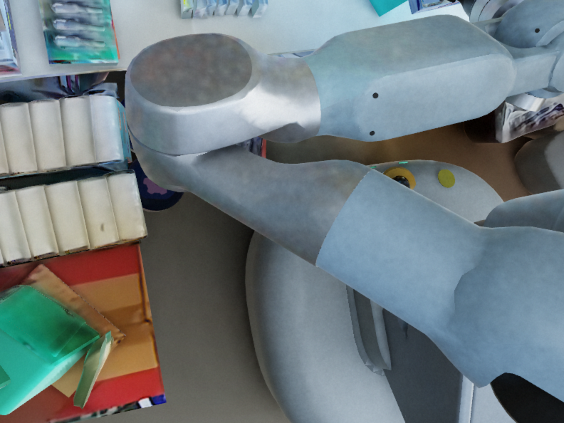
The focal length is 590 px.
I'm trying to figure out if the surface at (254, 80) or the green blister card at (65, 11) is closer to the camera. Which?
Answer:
The surface at (254, 80) sits closer.
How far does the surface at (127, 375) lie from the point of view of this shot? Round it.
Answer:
Roughly 0.80m from the viewpoint.
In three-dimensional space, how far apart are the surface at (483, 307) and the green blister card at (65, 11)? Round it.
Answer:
I get 0.68m.
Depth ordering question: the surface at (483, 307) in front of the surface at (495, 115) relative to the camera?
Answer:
yes
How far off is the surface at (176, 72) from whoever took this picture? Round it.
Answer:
That's 0.44m.
